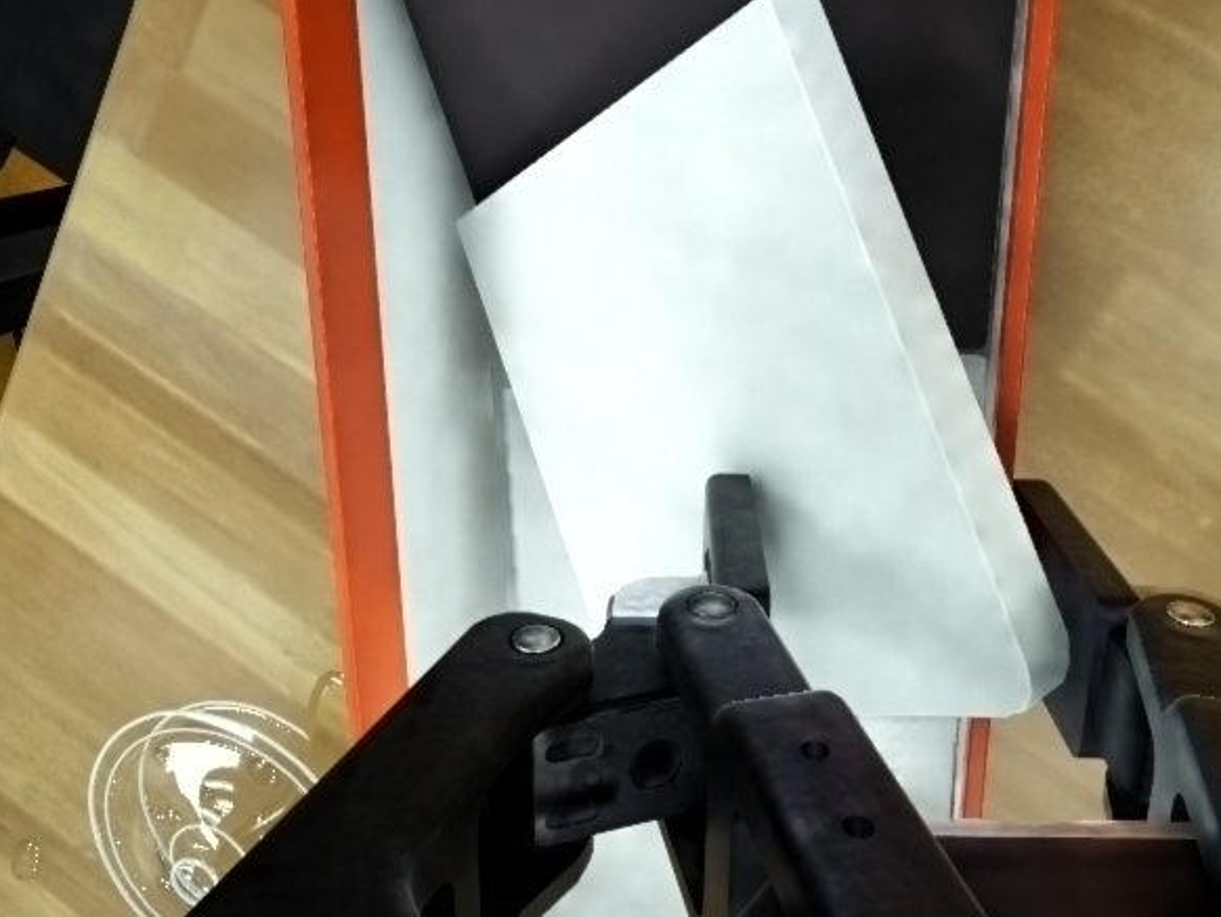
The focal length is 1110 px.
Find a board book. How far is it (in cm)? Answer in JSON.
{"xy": [701, 345], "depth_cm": 16.5}
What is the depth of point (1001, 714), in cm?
13.6
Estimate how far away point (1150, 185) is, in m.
0.223
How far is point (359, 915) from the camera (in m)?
0.079
